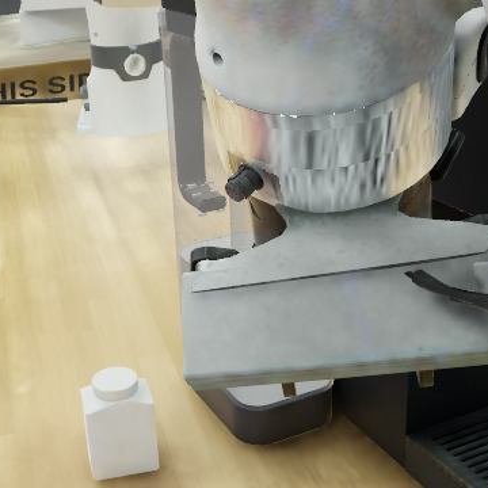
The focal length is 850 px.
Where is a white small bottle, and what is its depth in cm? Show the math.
Pixel: (114, 423)
Edge pixels: (85, 433), (155, 424)
Apparent span = √((155 − 85)² + (433 − 424)²) = 71 px
Physical span ≈ 4.7 cm
Distance from the camera = focal length × physical span ÷ apparent span = 850 × 4.7 ÷ 71 = 56.3 cm
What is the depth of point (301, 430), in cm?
60.1
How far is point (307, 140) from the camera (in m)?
0.275
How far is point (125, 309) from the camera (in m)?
0.805
